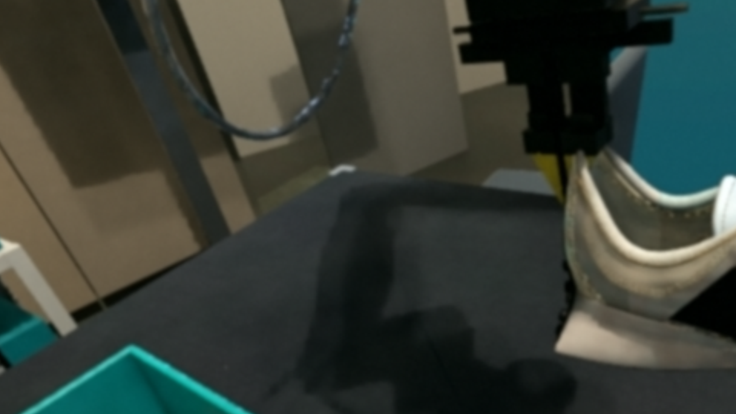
Query: How far is the point at (732, 243) located from the point at (627, 289), in cm? Roughly is fine. Tell me briefly.
Result: Just about 6 centimetres.
Query: Which is further off, the point at (151, 16) or the point at (627, 289)? Tell me briefly.
Result: The point at (151, 16) is farther.
Query: Checking: how far is the point at (626, 28) from my camera right now, in cm? Roughly is fine. Tell me briefly.
Result: Estimated at 25 centimetres.
Query: Is the point at (436, 204) at a shallower depth than the point at (546, 264)?
Result: no
Query: the camera and the point at (732, 243) less than 10 centimetres apart?
Result: no
